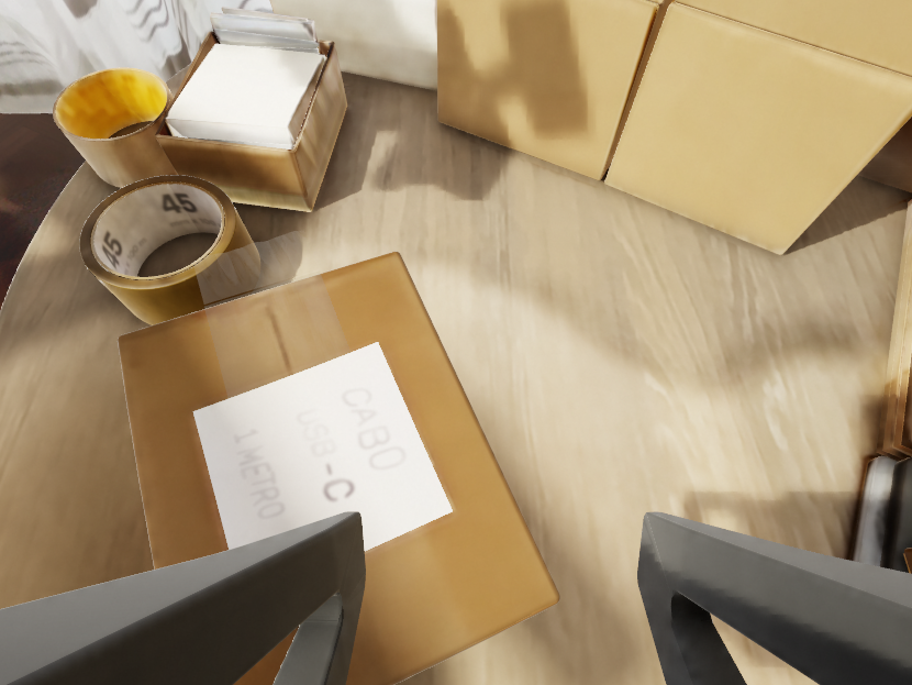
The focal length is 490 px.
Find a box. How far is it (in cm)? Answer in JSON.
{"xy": [779, 153], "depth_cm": 31.8}
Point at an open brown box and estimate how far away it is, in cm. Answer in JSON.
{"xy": [301, 166], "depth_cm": 34.5}
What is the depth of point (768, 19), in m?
0.27
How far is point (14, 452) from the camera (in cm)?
29.4
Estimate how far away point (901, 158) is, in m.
0.39
